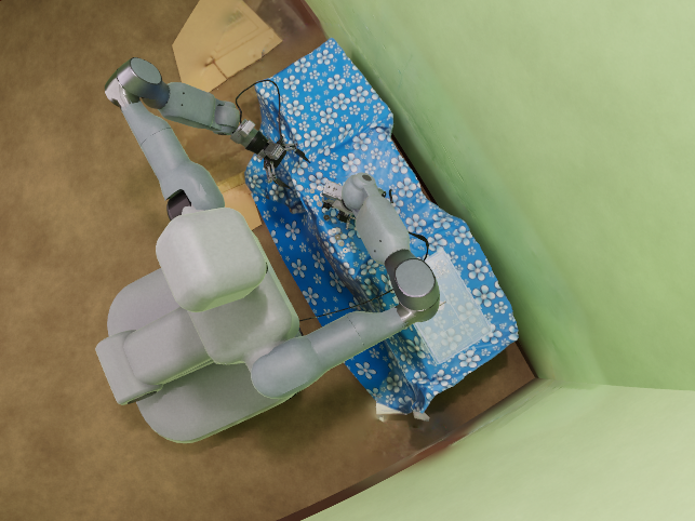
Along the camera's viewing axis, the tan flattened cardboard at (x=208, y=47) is 198.8 cm out.
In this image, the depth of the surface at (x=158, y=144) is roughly 103.2 cm.
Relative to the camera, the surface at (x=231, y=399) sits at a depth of 146.2 cm.
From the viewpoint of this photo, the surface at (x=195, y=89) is 120.9 cm away.
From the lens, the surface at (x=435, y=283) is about 101.8 cm away.
